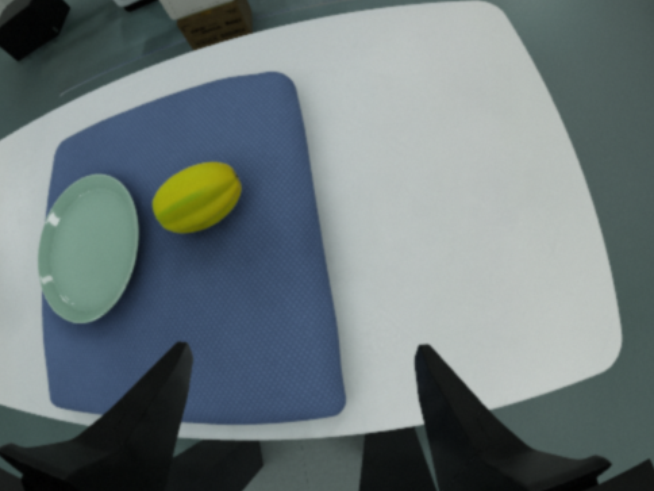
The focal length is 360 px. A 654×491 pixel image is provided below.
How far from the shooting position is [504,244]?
389 mm

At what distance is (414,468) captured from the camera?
621 millimetres

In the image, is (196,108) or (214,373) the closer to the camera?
(214,373)

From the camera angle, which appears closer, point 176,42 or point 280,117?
point 280,117

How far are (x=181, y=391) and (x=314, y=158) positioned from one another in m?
0.37

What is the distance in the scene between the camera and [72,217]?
1.363 feet

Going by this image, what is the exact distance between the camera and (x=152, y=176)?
0.41 meters

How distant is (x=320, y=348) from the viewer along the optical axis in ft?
1.15

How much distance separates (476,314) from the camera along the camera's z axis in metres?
0.38

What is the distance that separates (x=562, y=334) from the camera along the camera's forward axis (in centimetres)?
35.7

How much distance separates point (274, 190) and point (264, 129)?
0.08 meters

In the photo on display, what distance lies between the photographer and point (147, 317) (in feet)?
1.23

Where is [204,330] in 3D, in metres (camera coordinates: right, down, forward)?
(-0.132, 0.094, 0.365)

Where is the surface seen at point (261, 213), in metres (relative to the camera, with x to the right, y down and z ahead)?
(-0.072, -0.035, 0.383)

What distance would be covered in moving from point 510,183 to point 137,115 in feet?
1.71

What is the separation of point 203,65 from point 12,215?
487 mm

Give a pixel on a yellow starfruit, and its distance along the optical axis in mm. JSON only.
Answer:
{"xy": [210, 187], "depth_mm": 334}

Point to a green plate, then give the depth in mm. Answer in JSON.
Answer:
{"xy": [77, 236], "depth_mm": 409}

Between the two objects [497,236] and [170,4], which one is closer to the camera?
[497,236]
